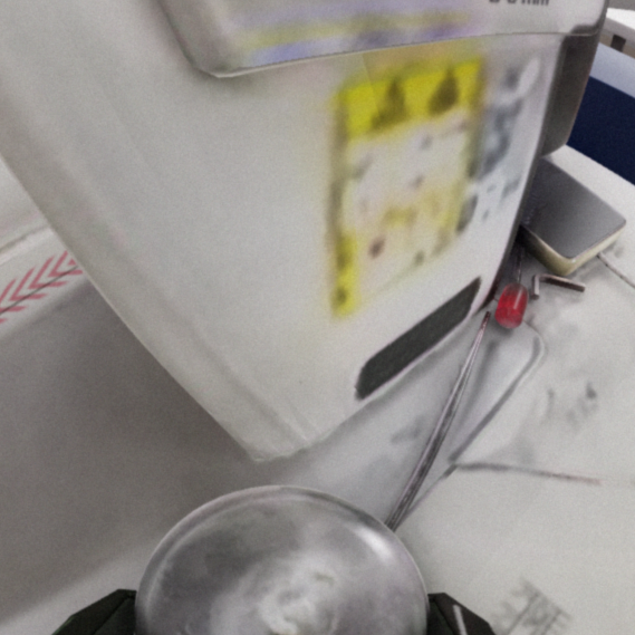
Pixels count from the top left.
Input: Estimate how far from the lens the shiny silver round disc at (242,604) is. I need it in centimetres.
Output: 7.9 centimetres
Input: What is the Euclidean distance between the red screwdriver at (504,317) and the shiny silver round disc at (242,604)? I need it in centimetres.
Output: 14.1 centimetres
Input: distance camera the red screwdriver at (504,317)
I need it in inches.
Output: 6.6 inches
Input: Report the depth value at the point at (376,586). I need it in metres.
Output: 0.083 metres
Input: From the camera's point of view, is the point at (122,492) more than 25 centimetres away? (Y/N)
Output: N
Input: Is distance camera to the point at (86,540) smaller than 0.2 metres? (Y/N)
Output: Y
